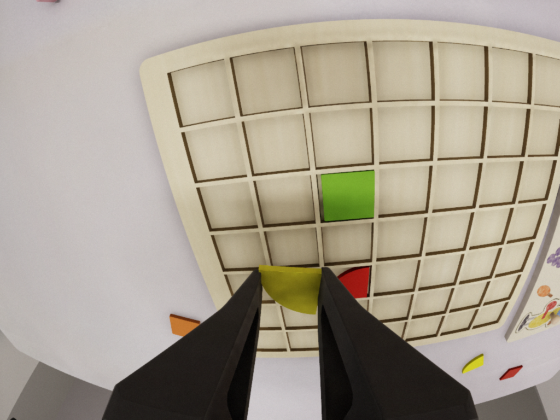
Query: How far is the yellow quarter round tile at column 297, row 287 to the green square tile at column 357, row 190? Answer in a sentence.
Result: Between the yellow quarter round tile at column 297, row 287 and the green square tile at column 357, row 190, the distance is 5.3 centimetres.
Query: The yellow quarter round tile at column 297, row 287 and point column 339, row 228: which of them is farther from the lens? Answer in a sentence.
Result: Comparing how far the yellow quarter round tile at column 297, row 287 and point column 339, row 228 are from the camera, the farther is point column 339, row 228.
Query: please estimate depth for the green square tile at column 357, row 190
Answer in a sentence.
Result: Measured from the camera, the green square tile at column 357, row 190 is 13.0 centimetres away.
